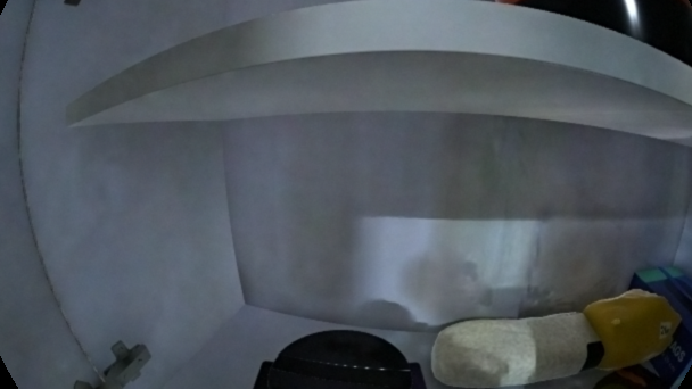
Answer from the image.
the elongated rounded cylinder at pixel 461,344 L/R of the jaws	right
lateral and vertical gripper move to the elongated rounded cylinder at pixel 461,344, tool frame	right by 0.13 meters, down by 0.11 meters
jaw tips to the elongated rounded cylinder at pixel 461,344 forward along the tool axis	0.12 meters
